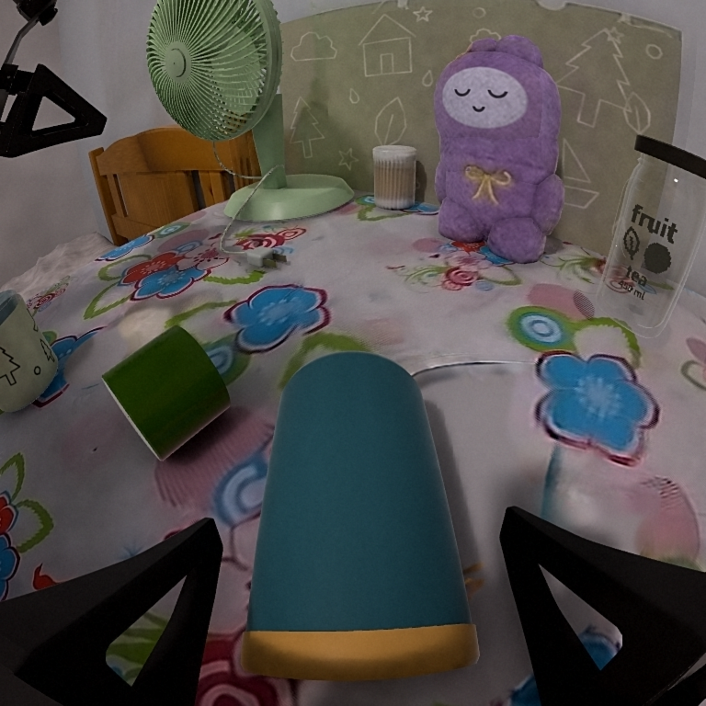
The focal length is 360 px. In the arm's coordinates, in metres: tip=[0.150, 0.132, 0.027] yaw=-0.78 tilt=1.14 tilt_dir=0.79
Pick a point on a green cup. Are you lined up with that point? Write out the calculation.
Green cup: pixel (152, 389)
Spot straight below the gripper: (362, 564)
Error right in the picture ≈ -0.087 m
Error up in the picture ≈ 0.056 m
Picture right, in the arm's axes = (cos(yaw), sin(yaw)) = (cos(-0.78), sin(-0.78)) = (0.711, -0.703)
Picture up, in the arm's axes = (-sin(yaw), cos(yaw)) = (0.703, 0.711)
Move = error right × picture right + error up × picture up = -0.087 × (0.711, -0.703) + 0.056 × (0.703, 0.711) = (-0.022, 0.101) m
Target = tip + move = (0.150, 0.132) + (-0.022, 0.101) = (0.128, 0.233) m
Length of the move = √((-0.022)² + 0.101²) = 0.103 m
Lined up (within 0.02 m)? 0.103 ≥ 0.02, so no
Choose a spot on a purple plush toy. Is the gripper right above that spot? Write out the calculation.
Purple plush toy: pixel (481, 130)
Spot straight below the gripper: (362, 564)
Error right in the picture ≈ 0.120 m
Error up in the picture ≈ 0.286 m
Picture right, in the arm's axes = (cos(yaw), sin(yaw)) = (cos(-0.78), sin(-0.78)) = (0.711, -0.703)
Picture up, in the arm's axes = (-sin(yaw), cos(yaw)) = (0.703, 0.711)
Move = error right × picture right + error up × picture up = 0.120 × (0.711, -0.703) + 0.286 × (0.703, 0.711) = (0.286, 0.119) m
Target = tip + move = (0.150, 0.132) + (0.286, 0.119) = (0.436, 0.251) m
Length of the move = √(0.286² + 0.119²) = 0.310 m
Lined up (within 0.02 m)? 0.310 ≥ 0.02, so no
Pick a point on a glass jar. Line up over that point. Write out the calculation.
Glass jar: pixel (659, 242)
Spot straight below the gripper: (362, 564)
Error right in the picture ≈ 0.216 m
Error up in the picture ≈ 0.142 m
Picture right, in the arm's axes = (cos(yaw), sin(yaw)) = (cos(-0.78), sin(-0.78)) = (0.711, -0.703)
Picture up, in the arm's axes = (-sin(yaw), cos(yaw)) = (0.703, 0.711)
Move = error right × picture right + error up × picture up = 0.216 × (0.711, -0.703) + 0.142 × (0.703, 0.711) = (0.253, -0.051) m
Target = tip + move = (0.150, 0.132) + (0.253, -0.051) = (0.403, 0.081) m
Length of the move = √(0.253² + (-0.051)²) = 0.258 m
Lined up before moving (within 0.02 m)? 0.258 ≥ 0.02, so no
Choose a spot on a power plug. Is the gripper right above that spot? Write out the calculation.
Power plug: pixel (263, 256)
Spot straight below the gripper: (362, 564)
Error right in the picture ≈ -0.079 m
Error up in the picture ≈ 0.252 m
Picture right, in the arm's axes = (cos(yaw), sin(yaw)) = (cos(-0.78), sin(-0.78)) = (0.711, -0.703)
Picture up, in the arm's axes = (-sin(yaw), cos(yaw)) = (0.703, 0.711)
Move = error right × picture right + error up × picture up = -0.079 × (0.711, -0.703) + 0.252 × (0.703, 0.711) = (0.121, 0.235) m
Target = tip + move = (0.150, 0.132) + (0.121, 0.235) = (0.271, 0.367) m
Length of the move = √(0.121² + 0.235²) = 0.264 m
Lined up (within 0.02 m)? 0.264 ≥ 0.02, so no
